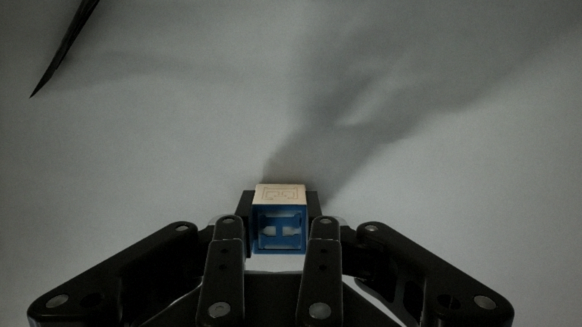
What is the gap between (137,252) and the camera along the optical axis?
4.31 inches

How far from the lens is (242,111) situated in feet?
0.571

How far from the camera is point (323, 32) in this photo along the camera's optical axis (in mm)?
162

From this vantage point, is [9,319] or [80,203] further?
[9,319]

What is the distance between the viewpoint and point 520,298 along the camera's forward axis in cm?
21.1

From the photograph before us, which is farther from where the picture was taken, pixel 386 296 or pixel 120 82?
pixel 120 82

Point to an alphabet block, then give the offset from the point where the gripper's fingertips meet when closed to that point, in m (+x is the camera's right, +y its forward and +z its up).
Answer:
(284, 210), offset (0.003, -0.021, 0.001)

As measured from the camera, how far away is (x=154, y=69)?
167 mm

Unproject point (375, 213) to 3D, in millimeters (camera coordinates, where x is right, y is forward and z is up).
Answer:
(53, 192, -31)

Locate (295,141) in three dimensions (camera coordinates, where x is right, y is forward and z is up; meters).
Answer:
(0.003, 0.179, 0.013)

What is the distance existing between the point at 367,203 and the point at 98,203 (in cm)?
16.6

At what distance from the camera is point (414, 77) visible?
168mm

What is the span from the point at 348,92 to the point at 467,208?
0.105 m

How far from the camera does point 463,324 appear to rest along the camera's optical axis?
0.266 ft

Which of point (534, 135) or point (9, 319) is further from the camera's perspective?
point (9, 319)

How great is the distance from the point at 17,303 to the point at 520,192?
13.31 inches

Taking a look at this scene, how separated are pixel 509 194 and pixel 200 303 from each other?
0.626 ft

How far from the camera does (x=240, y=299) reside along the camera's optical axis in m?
0.082
